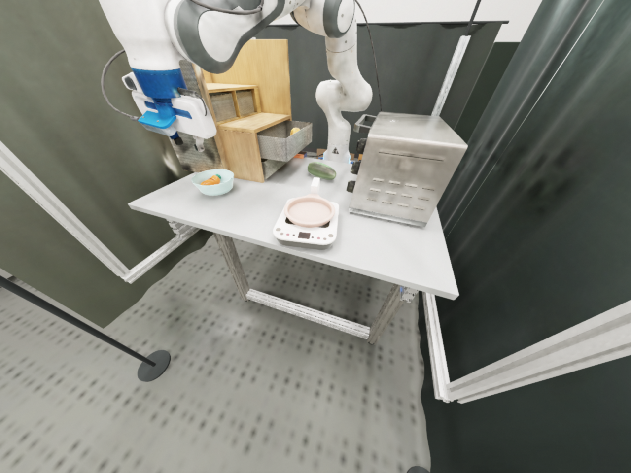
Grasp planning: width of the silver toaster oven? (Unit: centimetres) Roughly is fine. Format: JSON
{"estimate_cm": 20}
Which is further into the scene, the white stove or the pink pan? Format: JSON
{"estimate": "pink pan"}
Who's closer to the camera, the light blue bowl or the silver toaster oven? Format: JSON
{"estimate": "silver toaster oven"}
